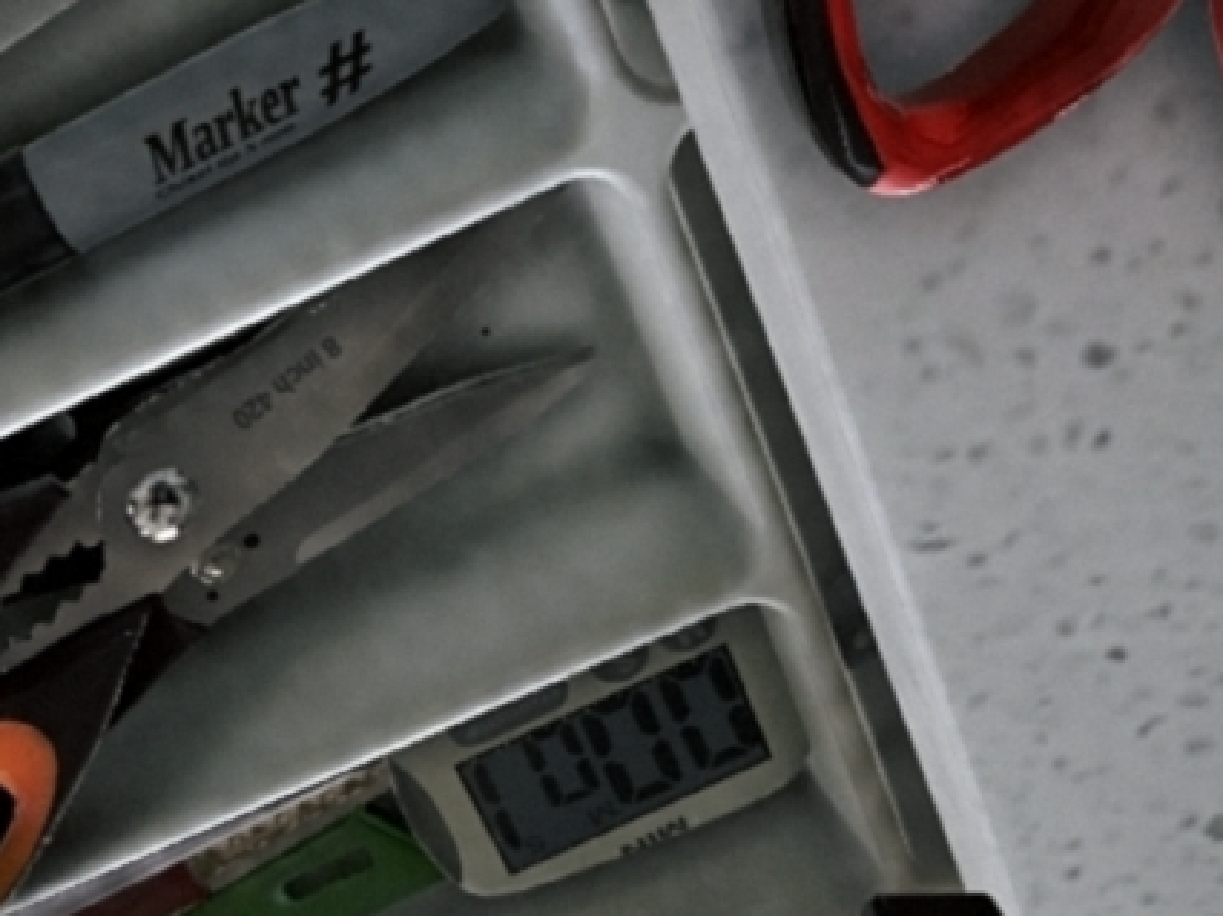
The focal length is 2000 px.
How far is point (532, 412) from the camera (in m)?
0.393
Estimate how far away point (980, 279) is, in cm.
22.6
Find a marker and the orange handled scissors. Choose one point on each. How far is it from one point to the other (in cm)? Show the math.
Marker: pixel (302, 73), depth ≈ 33.9 cm
Orange handled scissors: pixel (61, 699), depth ≈ 36.9 cm
Difference across the image ≈ 11.6 cm
Depth difference = 36.9 - 33.9 = 3.0 cm
Distance = sqrt(difference across the image^2 + depth difference^2) = sqrt(11.6^2 + 3.0^2) = 12.0 cm
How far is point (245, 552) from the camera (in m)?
0.388
